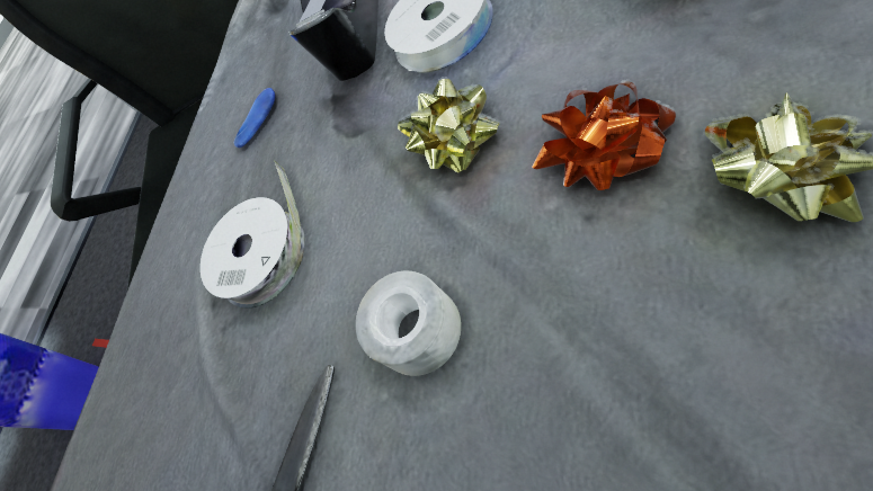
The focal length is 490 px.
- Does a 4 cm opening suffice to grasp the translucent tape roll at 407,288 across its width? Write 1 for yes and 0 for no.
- 0
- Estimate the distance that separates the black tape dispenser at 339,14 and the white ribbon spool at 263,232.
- 17.0 cm
